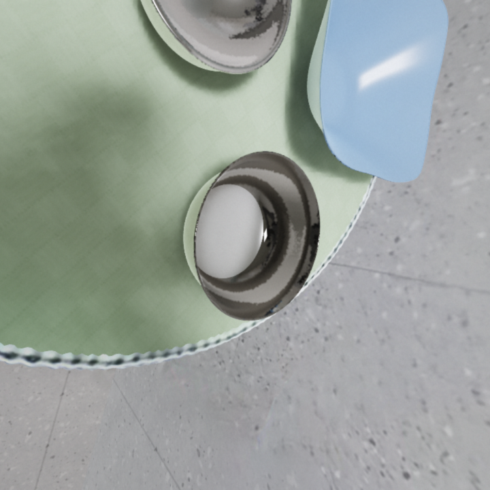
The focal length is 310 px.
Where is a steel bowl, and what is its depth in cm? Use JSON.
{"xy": [264, 233], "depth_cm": 29.5}
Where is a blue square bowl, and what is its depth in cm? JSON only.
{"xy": [369, 71], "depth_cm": 33.9}
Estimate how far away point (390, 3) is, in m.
0.297
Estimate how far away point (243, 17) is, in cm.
23.2
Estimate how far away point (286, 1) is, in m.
0.223
